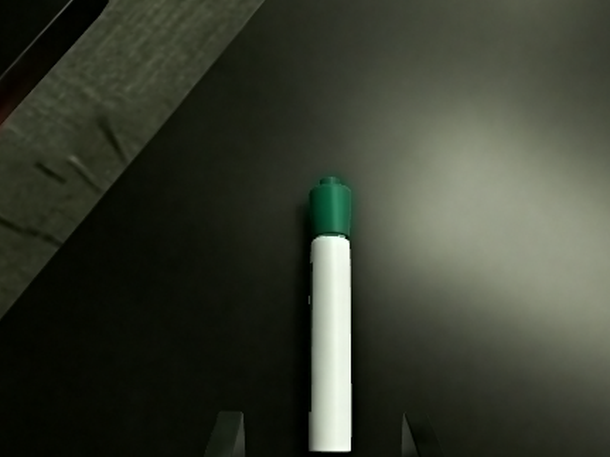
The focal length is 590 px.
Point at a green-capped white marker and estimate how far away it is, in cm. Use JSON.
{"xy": [331, 361], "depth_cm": 24.5}
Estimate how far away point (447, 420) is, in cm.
25.6
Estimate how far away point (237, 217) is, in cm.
28.2
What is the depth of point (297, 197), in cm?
28.4
